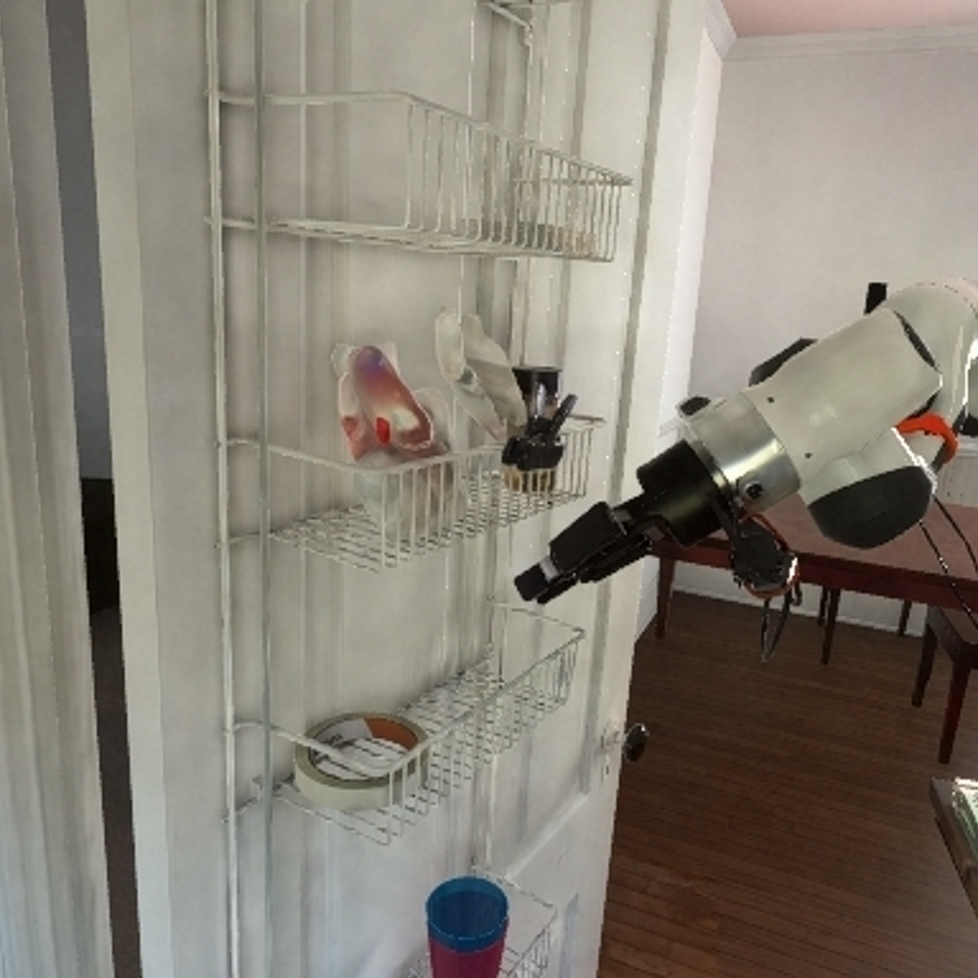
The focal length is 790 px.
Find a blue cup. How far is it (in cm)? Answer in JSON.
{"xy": [472, 907], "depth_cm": 77.4}
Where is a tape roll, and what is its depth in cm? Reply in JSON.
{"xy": [355, 800], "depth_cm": 54.3}
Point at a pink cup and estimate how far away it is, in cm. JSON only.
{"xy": [490, 963], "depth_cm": 71.7}
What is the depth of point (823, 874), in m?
2.07
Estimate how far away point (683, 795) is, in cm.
237.0
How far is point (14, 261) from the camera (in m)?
0.40
